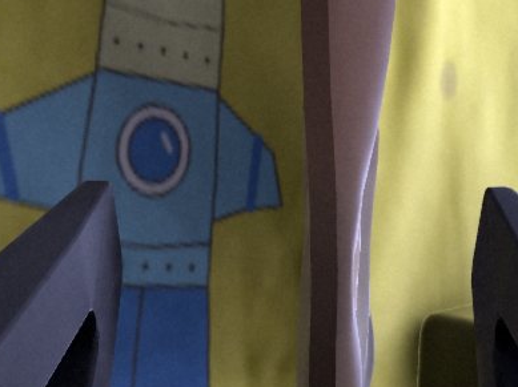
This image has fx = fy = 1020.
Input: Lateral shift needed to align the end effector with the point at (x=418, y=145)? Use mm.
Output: right 47
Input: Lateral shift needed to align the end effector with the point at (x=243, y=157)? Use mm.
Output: left 23
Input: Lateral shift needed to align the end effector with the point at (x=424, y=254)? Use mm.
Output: right 50
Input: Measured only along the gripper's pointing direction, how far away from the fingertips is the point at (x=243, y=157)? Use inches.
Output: 8
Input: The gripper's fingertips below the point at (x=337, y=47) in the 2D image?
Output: yes
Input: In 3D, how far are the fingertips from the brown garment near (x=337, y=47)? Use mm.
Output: 21
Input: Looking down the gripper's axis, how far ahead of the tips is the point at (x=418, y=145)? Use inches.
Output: 10
